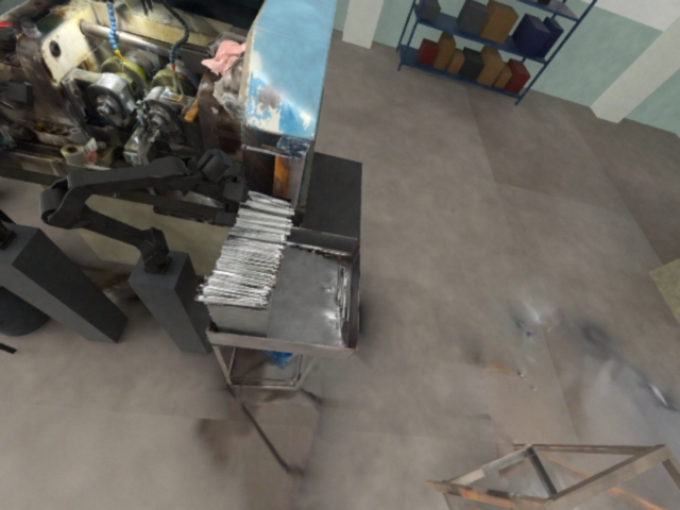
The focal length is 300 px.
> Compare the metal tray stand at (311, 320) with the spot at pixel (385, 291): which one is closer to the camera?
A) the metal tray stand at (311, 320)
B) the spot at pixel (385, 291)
A
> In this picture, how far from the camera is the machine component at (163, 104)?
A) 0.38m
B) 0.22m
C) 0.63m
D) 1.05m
D
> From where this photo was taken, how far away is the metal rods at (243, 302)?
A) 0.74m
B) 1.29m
A
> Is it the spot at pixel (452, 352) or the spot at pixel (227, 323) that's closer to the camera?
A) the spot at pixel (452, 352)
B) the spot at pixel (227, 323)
B
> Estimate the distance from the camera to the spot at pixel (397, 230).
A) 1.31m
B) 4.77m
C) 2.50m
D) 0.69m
C
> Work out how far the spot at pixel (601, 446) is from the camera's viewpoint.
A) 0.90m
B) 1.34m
B
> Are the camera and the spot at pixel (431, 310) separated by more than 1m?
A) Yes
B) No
A
